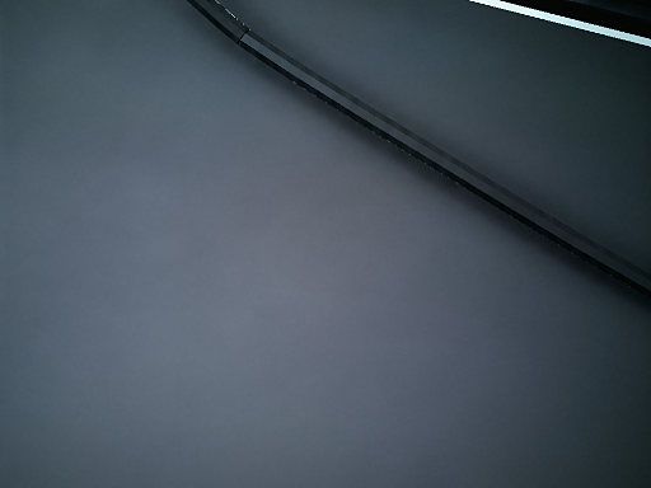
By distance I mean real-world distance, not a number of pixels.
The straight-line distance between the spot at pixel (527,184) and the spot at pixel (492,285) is 34 millimeters.
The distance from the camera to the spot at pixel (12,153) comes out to 726 millimeters.
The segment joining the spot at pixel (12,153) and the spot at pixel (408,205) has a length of 124 millimeters.
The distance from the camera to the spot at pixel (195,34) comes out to 736 millimeters.
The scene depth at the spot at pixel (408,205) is 701 millimeters.
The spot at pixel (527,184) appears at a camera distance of 699 millimeters.
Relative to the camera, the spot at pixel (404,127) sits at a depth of 701 millimeters.
